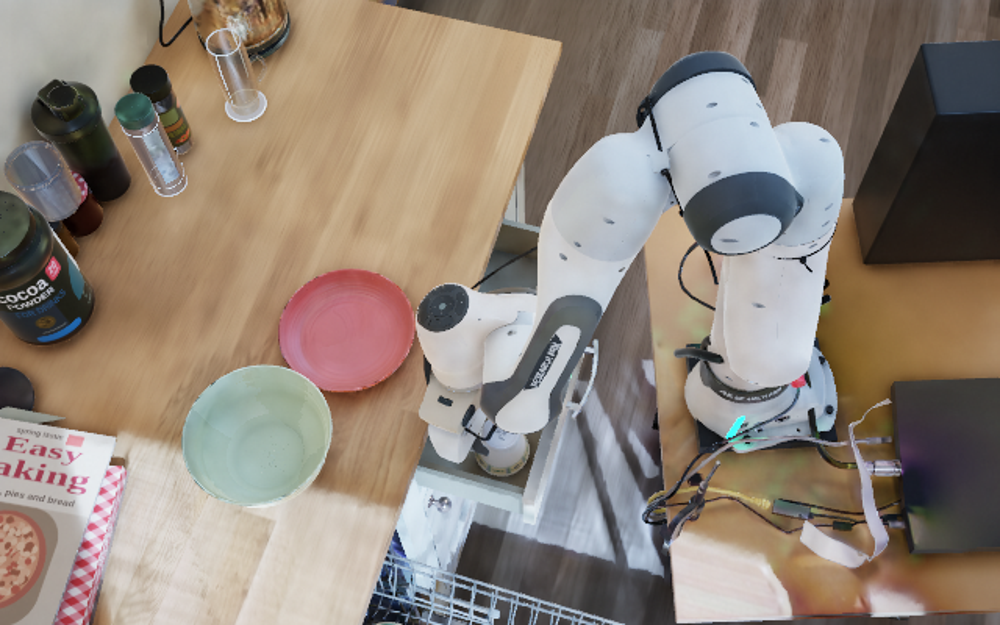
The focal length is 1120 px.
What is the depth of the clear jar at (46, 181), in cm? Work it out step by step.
Real span ≈ 11.8 cm
Edges: (17, 147), (73, 213)
Apparent span = √((73 - 17)² + (213 - 147)²) = 87 px
Distance from the camera = focal length × real span / apparent span = 1120 × 11.8 / 87 = 151.9 cm
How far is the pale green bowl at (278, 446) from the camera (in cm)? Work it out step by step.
Real span ≈ 19.3 cm
Edges: (181, 436), (330, 436)
Apparent span = 330 - 181 = 149 px
Distance from the camera = focal length × real span / apparent span = 1120 × 19.3 / 149 = 145.1 cm
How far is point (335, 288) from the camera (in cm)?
165.3
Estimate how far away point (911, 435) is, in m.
1.651
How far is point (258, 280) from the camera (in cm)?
167.1
